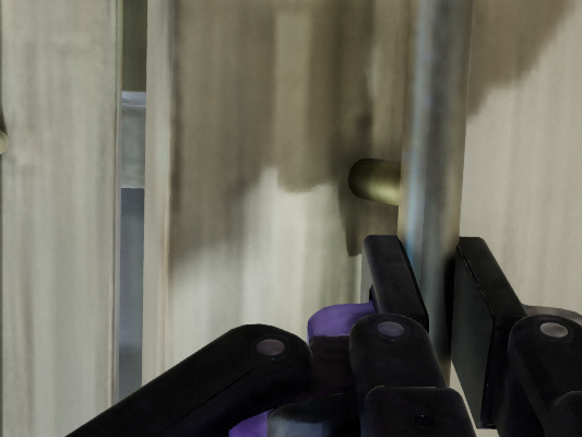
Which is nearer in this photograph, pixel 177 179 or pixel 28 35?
pixel 177 179

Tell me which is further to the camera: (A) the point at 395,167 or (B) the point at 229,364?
(A) the point at 395,167

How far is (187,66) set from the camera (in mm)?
164

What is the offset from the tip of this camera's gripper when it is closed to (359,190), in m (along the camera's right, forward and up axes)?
(-0.012, 0.009, 0.018)

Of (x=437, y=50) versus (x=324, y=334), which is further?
(x=437, y=50)

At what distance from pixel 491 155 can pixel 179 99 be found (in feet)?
0.26

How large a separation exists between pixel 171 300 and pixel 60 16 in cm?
16.3

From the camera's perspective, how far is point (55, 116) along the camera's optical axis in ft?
0.98

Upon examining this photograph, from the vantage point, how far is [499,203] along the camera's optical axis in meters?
0.20

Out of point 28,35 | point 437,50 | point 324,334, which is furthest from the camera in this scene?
point 28,35

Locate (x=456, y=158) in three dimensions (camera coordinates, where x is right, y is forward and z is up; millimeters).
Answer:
(31, 157, 11)

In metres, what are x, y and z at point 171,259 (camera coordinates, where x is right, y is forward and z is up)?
(-0.024, 0.168, -0.008)

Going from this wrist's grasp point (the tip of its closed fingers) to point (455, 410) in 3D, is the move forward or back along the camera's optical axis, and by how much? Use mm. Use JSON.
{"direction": "back", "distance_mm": 74}

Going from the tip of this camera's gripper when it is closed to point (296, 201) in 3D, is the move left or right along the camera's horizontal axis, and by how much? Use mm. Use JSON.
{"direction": "left", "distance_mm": 25}

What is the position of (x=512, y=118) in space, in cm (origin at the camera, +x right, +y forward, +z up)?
(5.3, 20.0, 2.4)

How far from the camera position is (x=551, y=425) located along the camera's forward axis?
4.18 inches

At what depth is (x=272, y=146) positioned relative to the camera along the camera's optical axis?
17.4 cm

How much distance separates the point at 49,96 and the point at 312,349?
200 mm

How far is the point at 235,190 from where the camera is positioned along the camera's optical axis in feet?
0.56

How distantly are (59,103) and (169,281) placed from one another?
5.97 inches

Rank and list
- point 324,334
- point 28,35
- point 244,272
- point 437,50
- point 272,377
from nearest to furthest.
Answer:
1. point 272,377
2. point 324,334
3. point 437,50
4. point 244,272
5. point 28,35

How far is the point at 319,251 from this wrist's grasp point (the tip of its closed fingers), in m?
0.02

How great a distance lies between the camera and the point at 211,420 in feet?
0.34

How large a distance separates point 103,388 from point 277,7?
0.19 meters

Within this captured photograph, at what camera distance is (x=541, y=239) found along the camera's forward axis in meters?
0.21

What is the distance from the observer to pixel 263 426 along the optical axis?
4.61 inches

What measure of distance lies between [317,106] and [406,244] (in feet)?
0.12
